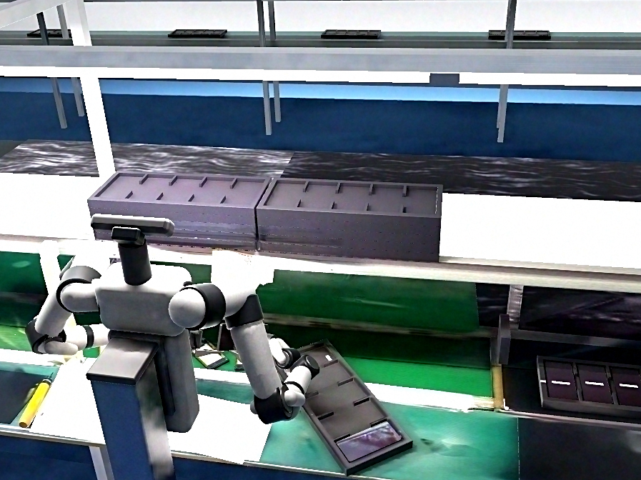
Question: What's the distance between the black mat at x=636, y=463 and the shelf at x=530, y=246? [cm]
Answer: around 61 centimeters

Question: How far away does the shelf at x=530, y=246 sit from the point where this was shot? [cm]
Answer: around 191 centimeters

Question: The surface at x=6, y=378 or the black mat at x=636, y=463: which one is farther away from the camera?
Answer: the surface at x=6, y=378

